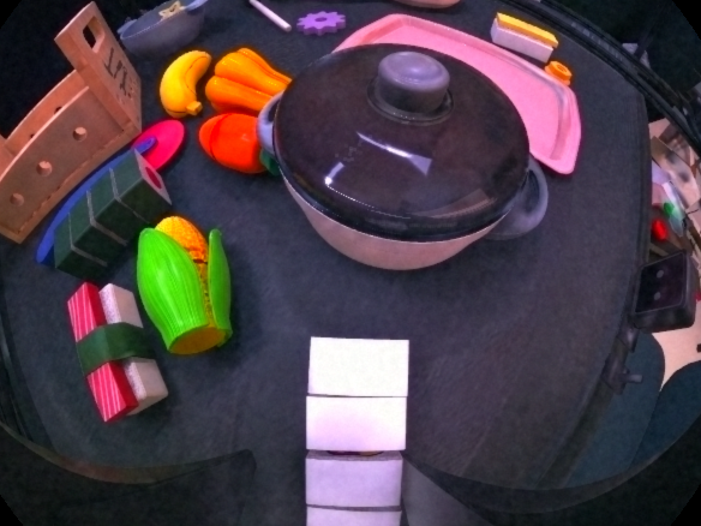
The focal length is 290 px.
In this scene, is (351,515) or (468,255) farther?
(468,255)

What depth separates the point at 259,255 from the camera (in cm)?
15.5

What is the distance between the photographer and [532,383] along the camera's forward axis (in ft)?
0.417

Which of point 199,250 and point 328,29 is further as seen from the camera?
point 328,29

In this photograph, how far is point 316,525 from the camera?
78 mm

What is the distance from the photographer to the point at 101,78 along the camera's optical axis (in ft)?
0.425

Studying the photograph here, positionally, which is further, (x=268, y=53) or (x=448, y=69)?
(x=268, y=53)

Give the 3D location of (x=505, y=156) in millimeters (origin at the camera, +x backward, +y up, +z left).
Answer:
(-92, 40, -59)

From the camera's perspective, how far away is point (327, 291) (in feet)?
0.484

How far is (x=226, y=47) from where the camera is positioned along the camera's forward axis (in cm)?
23.7

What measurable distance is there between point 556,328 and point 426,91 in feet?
0.476

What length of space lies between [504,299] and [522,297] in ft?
0.041

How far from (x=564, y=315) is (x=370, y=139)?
0.150 m

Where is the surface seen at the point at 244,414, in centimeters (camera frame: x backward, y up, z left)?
(-12.7, -7.8, 5.4)

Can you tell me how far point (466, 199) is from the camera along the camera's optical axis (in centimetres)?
8.8

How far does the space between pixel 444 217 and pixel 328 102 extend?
0.063m

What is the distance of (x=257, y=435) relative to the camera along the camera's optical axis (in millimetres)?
123
